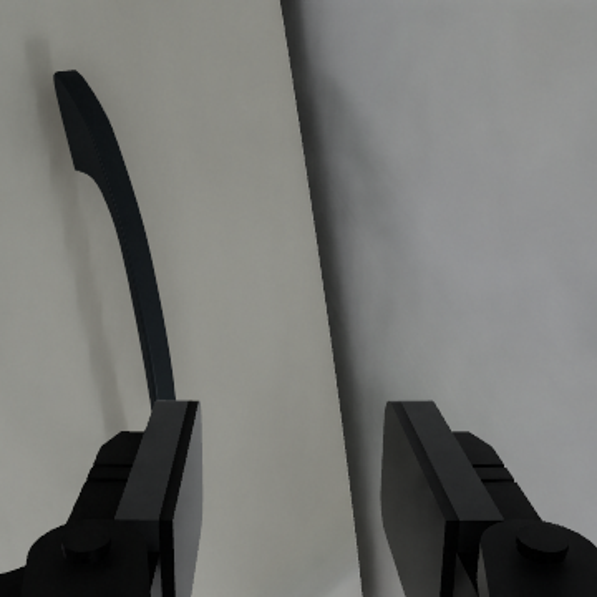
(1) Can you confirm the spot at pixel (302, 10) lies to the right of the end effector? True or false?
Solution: True.
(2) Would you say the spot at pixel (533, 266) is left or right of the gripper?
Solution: Right, as far as I can tell.
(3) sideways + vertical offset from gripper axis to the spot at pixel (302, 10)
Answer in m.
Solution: You'd move 0.010 meters to the right and 0.079 meters up.
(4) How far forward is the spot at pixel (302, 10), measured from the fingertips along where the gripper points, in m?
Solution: 0.172 meters.
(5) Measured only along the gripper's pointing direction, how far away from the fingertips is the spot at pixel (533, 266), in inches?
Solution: 4.3 inches in the pointing direction.
